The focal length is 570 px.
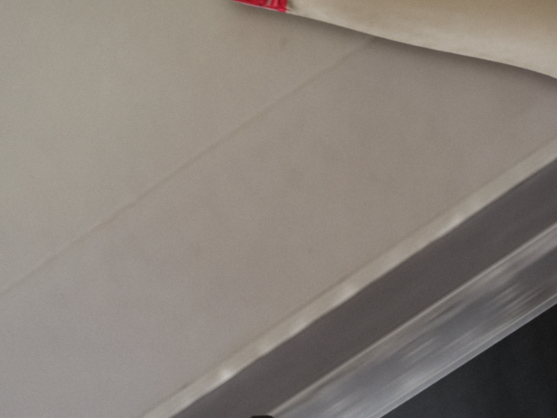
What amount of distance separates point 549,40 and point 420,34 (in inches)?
1.07

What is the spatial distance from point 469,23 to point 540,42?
16mm

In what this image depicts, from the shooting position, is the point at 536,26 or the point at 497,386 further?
the point at 497,386

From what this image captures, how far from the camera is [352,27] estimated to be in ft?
0.412

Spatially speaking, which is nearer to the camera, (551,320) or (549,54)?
(549,54)

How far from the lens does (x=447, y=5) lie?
0.120m

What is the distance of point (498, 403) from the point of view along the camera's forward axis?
0.677 m

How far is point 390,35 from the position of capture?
12.5 centimetres

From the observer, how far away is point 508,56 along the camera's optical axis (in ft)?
0.409

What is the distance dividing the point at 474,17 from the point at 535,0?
0.042 feet

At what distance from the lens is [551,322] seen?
0.669 meters

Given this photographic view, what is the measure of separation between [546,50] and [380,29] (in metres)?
0.036

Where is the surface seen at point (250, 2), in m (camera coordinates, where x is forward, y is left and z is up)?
(0.126, 0.006, 0.046)

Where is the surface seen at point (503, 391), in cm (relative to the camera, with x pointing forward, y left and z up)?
(67.5, -26.7, -21.6)

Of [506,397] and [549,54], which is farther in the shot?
[506,397]

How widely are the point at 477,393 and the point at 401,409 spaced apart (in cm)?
9.2

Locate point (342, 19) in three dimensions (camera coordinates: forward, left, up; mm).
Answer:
(124, -14, 41)

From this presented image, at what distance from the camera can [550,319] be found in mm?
669

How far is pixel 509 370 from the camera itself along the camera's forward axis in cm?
67.3

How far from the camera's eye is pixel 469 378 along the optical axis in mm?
673
